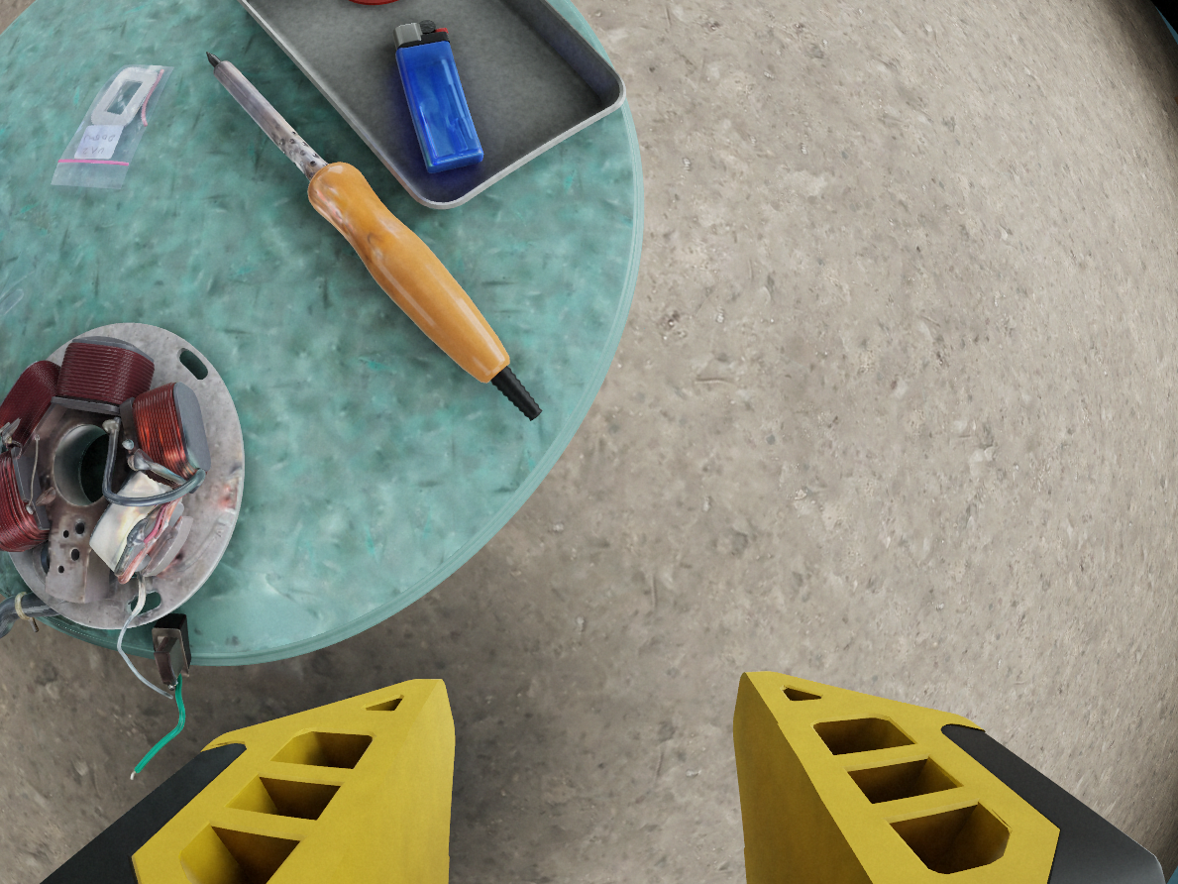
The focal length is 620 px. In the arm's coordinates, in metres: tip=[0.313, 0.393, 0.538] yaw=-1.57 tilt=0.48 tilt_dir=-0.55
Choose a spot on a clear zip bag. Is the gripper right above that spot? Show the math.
Clear zip bag: at (116, 152)
Going straight down, the gripper lands at: (444, 491)
Offset right in the image ≈ -0.174 m
Offset up in the image ≈ 0.187 m
Image right, in the arm's axes = (cos(yaw), sin(yaw)) = (cos(-1.57), sin(-1.57)) = (0.001, -1.000)
Image up, in the arm's axes = (-sin(yaw), cos(yaw)) = (1.000, 0.001)
Move = offset right · image right + offset up · image up = -0.174 · (0.001, -1.000) + 0.187 · (1.000, 0.001) = (0.187, 0.174) m
Target = tip + move = (0.313, 0.393) + (0.187, 0.174) = (0.500, 0.567) m
Length of the move = √(0.187² + 0.174²) = 0.255 m
Lined up (within 0.02 m)? 0.255 ≥ 0.02, so no
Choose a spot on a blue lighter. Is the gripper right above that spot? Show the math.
Blue lighter: at (429, 81)
Going straight down, the gripper lands at: (444, 491)
Offset right in the image ≈ -0.026 m
Offset up in the image ≈ 0.205 m
Image right, in the arm's axes = (cos(yaw), sin(yaw)) = (cos(-1.57), sin(-1.57)) = (0.001, -1.000)
Image up, in the arm's axes = (-sin(yaw), cos(yaw)) = (1.000, 0.001)
Move = offset right · image right + offset up · image up = -0.026 · (0.001, -1.000) + 0.205 · (1.000, 0.001) = (0.205, 0.026) m
Target = tip + move = (0.313, 0.393) + (0.205, 0.026) = (0.518, 0.419) m
Length of the move = √(0.205² + 0.026²) = 0.207 m
Lined up (within 0.02 m)? 0.207 ≥ 0.02, so no
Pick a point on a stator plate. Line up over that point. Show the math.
Stator plate: at (108, 378)
Going straight down, the gripper lands at: (444, 491)
Offset right in the image ≈ -0.144 m
Offset up in the image ≈ 0.074 m
Image right, in the arm's axes = (cos(yaw), sin(yaw)) = (cos(-1.57), sin(-1.57)) = (0.001, -1.000)
Image up, in the arm's axes = (-sin(yaw), cos(yaw)) = (1.000, 0.001)
Move = offset right · image right + offset up · image up = -0.144 · (0.001, -1.000) + 0.074 · (1.000, 0.001) = (0.074, 0.144) m
Target = tip + move = (0.313, 0.393) + (0.074, 0.144) = (0.387, 0.537) m
Length of the move = √(0.074² + 0.144²) = 0.162 m
Already lined up (within 0.02 m)? 0.162 ≥ 0.02, so no
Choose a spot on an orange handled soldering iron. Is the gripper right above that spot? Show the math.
Orange handled soldering iron: at (395, 276)
Going straight down, the gripper lands at: (444, 491)
Offset right in the image ≈ -0.035 m
Offset up in the image ≈ 0.109 m
Image right, in the arm's axes = (cos(yaw), sin(yaw)) = (cos(-1.57), sin(-1.57)) = (0.001, -1.000)
Image up, in the arm's axes = (-sin(yaw), cos(yaw)) = (1.000, 0.001)
Move = offset right · image right + offset up · image up = -0.035 · (0.001, -1.000) + 0.109 · (1.000, 0.001) = (0.109, 0.035) m
Target = tip + move = (0.313, 0.393) + (0.109, 0.035) = (0.422, 0.428) m
Length of the move = √(0.109² + 0.035²) = 0.114 m
Lined up (within 0.02 m)? 0.114 ≥ 0.02, so no
